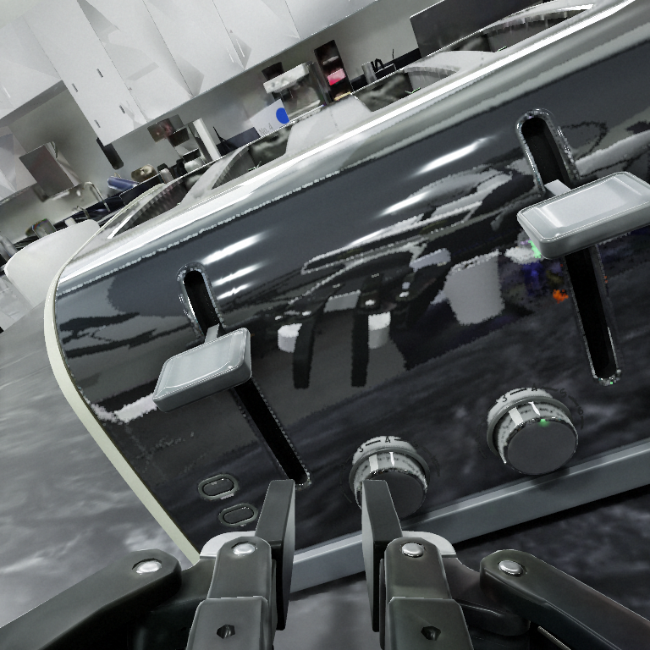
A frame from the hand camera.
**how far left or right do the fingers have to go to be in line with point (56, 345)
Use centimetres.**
Left 10.1cm

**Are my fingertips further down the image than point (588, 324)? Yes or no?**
Yes

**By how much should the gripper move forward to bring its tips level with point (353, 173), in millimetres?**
27mm

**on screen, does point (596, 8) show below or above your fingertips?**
Above

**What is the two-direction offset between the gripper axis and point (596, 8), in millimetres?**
Right 92mm, then up 161mm

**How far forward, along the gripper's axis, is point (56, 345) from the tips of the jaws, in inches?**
1.6in

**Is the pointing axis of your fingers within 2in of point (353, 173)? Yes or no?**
No

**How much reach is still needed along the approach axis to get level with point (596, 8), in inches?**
1.4in

